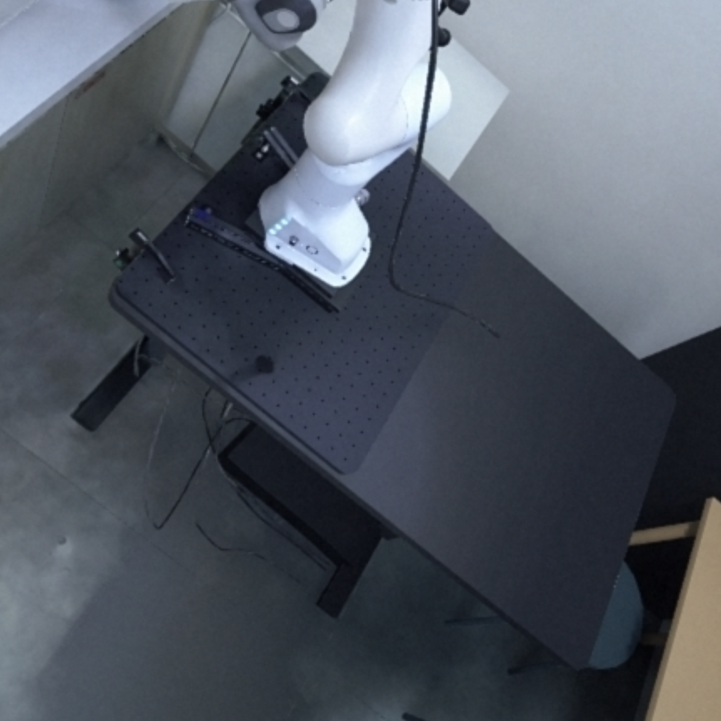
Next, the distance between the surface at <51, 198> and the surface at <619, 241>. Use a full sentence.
The direct distance between the surface at <51, 198> and the surface at <619, 241> works out to 1.64 m.

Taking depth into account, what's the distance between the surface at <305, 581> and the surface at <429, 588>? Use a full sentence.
A string stretched from the surface at <305, 581> to the surface at <429, 588> would measure 0.41 m.

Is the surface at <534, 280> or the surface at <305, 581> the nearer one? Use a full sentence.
The surface at <534, 280> and the surface at <305, 581> differ in depth, and the closer of them is the surface at <534, 280>.

